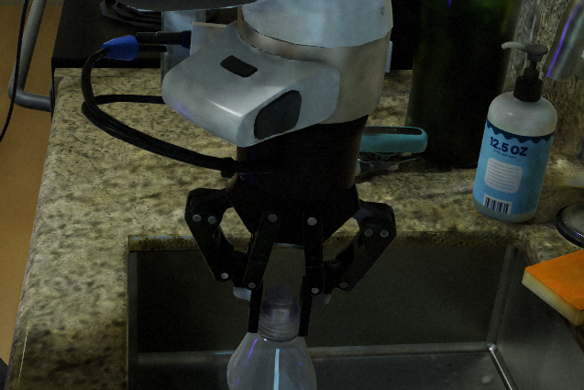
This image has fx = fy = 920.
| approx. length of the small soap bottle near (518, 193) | 5 inches |
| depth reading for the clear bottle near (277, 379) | 24 inches |
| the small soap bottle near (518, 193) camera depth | 36 inches |
